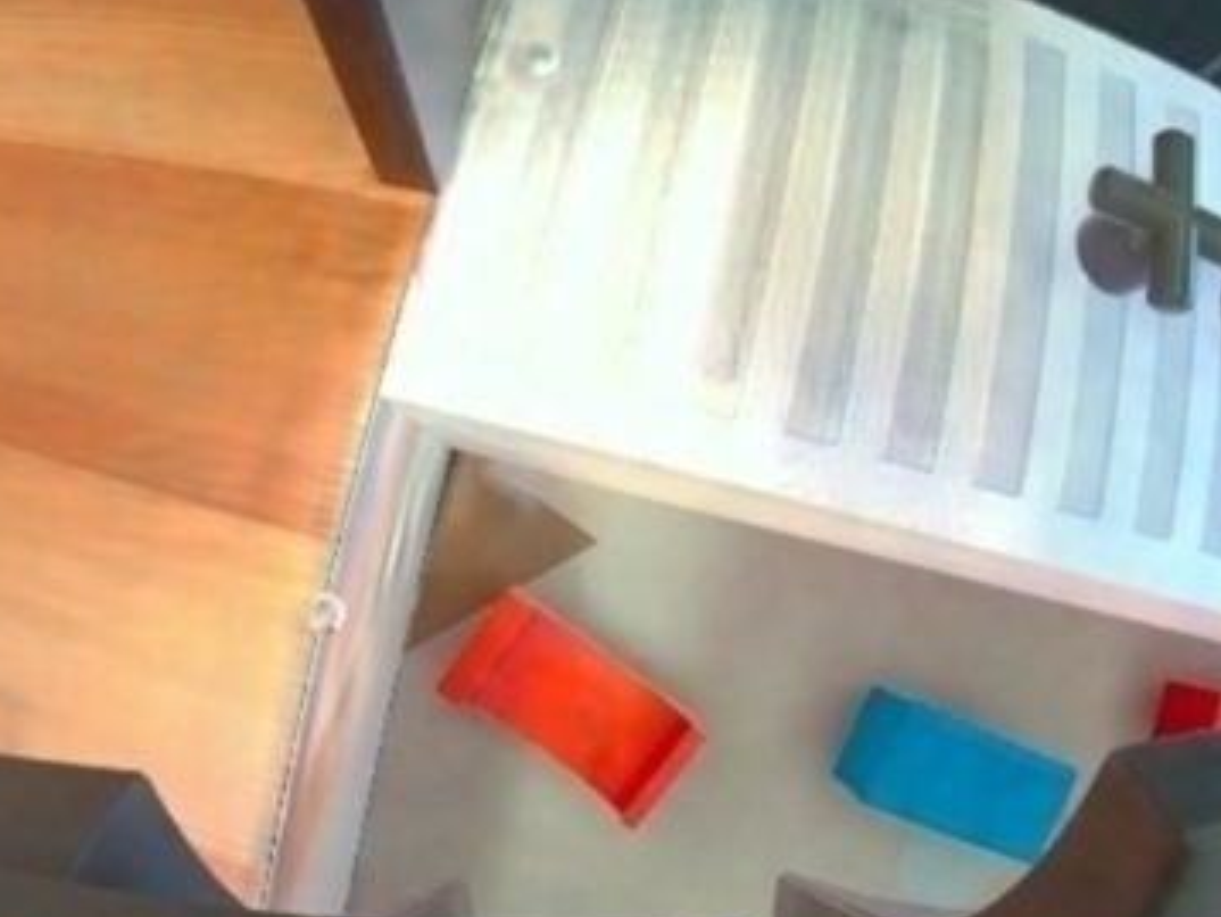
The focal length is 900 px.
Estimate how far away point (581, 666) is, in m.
0.224
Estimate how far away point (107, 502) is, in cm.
14.6
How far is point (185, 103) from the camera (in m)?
0.152
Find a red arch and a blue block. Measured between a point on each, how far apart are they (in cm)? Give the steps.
Red arch: pixel (503, 656), depth ≈ 21.5 cm
Blue block: pixel (963, 775), depth ≈ 20.5 cm
Offset across the image ≈ 12.1 cm
Depth offset = 21.5 - 20.5 = 1.0 cm
Straight-line distance = sqrt(offset across the image^2 + depth offset^2) = sqrt(12.1^2 + 1.0^2) = 12.1 cm
